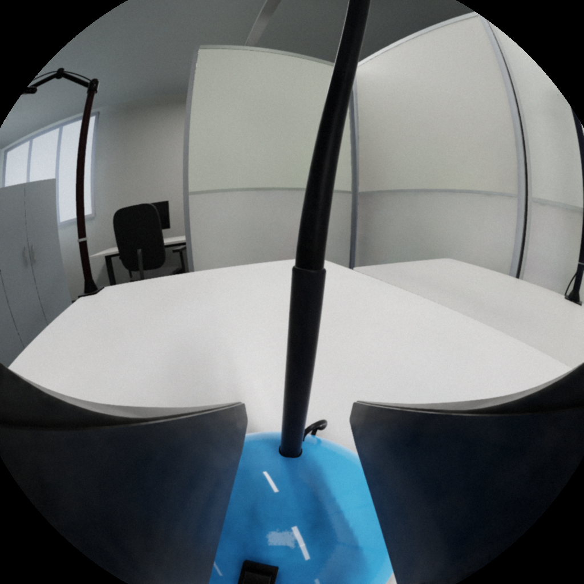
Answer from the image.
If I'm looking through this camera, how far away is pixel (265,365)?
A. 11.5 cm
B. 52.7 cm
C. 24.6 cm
C. 24.6 cm
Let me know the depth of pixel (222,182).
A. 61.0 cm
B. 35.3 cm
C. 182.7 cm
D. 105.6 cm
D. 105.6 cm
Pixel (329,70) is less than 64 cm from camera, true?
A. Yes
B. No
B. No
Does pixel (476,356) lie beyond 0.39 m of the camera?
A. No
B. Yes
A. No
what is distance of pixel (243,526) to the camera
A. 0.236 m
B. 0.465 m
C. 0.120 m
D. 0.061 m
D. 0.061 m
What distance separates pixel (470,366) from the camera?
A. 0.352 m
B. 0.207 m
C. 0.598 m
B. 0.207 m
